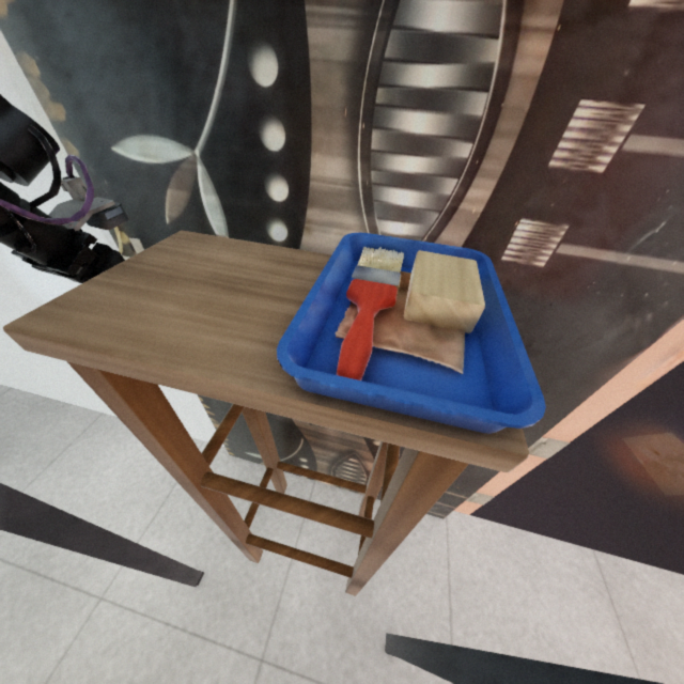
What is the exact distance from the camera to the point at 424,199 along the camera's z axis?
1.224 feet

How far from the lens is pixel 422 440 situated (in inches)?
7.21

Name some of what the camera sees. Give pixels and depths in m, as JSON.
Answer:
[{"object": "wooden sanding block", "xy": [454, 282], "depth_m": 0.240}, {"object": "brush", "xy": [355, 354], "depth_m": 0.192}]

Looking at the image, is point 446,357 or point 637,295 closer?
point 446,357

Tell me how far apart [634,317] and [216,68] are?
2.242ft

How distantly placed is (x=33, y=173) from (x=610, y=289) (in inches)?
29.73

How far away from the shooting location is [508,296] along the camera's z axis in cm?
43.5

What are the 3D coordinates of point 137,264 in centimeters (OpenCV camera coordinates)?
(-23.6, -8.9, 30.7)

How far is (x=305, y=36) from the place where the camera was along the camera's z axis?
29.8 cm

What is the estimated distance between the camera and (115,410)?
312 mm

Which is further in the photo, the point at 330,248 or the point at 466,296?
the point at 330,248

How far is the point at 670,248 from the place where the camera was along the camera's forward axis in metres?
0.341

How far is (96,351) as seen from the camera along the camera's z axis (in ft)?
0.691

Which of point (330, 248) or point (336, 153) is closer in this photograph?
point (336, 153)

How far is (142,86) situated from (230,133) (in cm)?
13.0

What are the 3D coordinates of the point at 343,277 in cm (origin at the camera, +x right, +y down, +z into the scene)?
(0.2, -7.3, 30.1)

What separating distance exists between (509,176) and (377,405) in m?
0.347

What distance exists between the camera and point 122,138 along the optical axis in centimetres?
42.2
